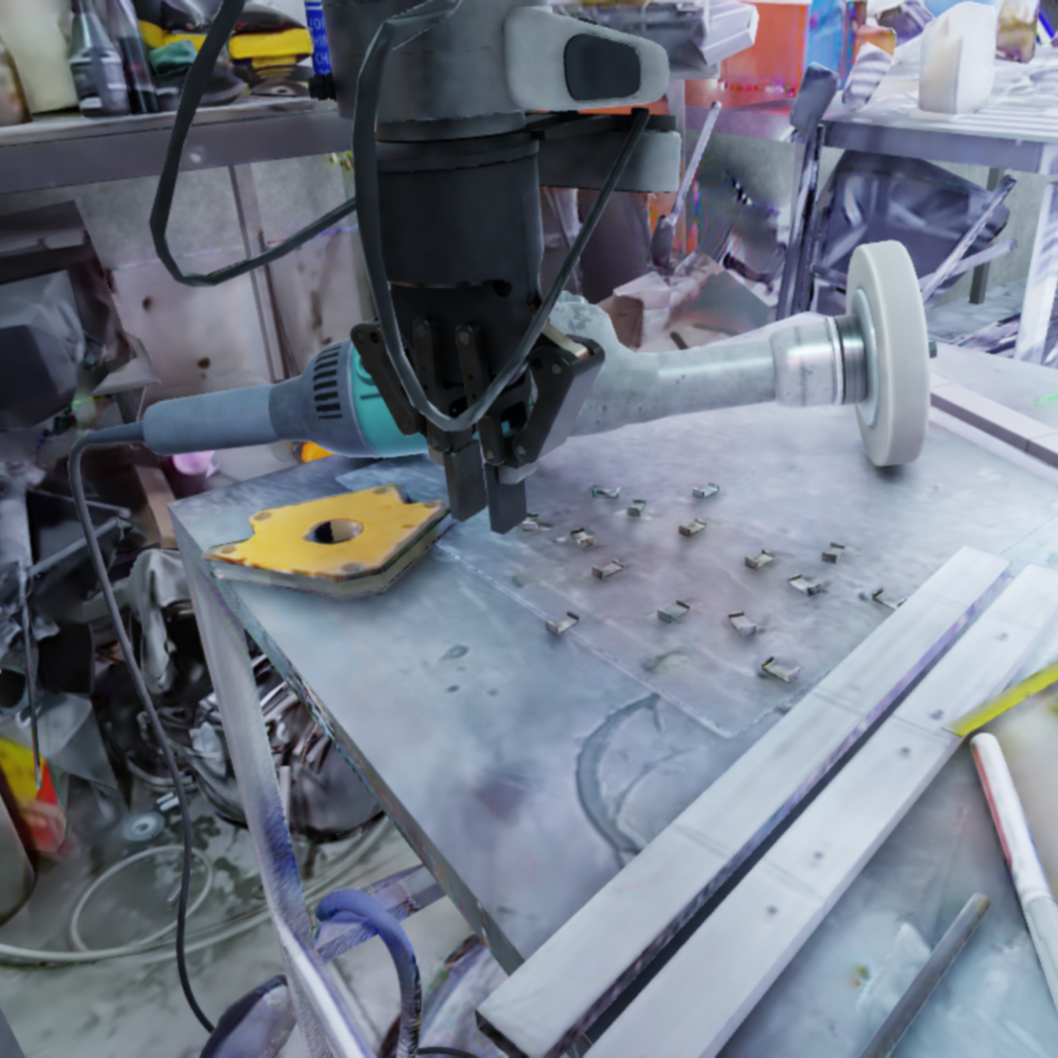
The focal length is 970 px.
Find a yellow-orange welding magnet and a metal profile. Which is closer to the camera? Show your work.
Yellow-orange welding magnet: pixel (314, 544), depth ~ 54.1 cm
Metal profile: pixel (598, 940), depth ~ 31.2 cm
Depths: 31.2 < 54.1
Answer: metal profile
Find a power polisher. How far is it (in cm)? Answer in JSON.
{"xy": [883, 318], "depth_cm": 54.2}
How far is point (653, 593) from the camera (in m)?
0.51
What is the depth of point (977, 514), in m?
0.56
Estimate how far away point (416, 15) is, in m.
0.20
